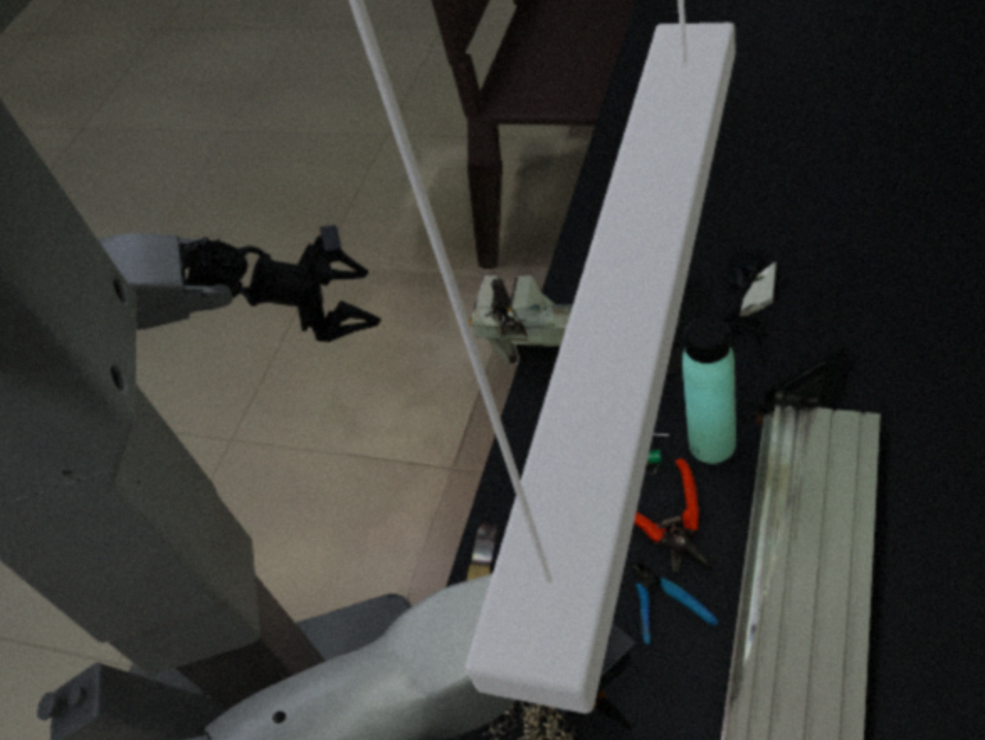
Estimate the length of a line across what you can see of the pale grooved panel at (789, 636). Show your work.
Actual size ≈ 14.3 cm
Edges: (734, 631), (868, 644)
Size in pixels = sqrt((868 - 734)^2 + (644 - 631)^2) = 135 px
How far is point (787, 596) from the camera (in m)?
1.134
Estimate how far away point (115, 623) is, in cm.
115.3
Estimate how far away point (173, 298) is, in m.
1.240
